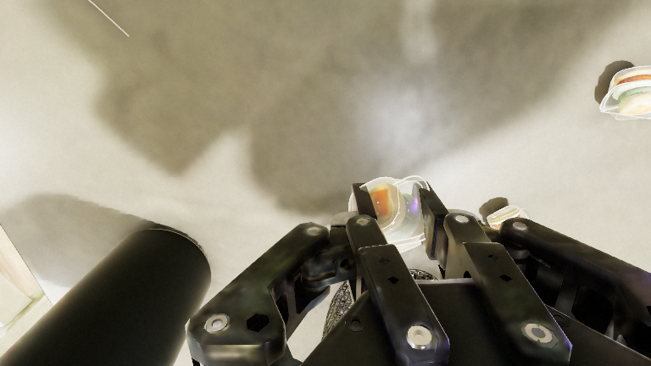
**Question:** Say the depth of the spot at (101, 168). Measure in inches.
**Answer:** approx. 11.0 in

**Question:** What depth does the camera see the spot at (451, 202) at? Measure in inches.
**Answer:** approx. 11.6 in

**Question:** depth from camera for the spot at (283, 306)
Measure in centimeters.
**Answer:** approx. 10.6 cm

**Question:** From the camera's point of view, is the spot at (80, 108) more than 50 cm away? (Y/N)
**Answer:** N

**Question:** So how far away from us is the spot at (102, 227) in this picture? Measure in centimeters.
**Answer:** approx. 30.0 cm

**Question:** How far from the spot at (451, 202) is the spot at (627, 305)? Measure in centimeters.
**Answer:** approx. 21.3 cm

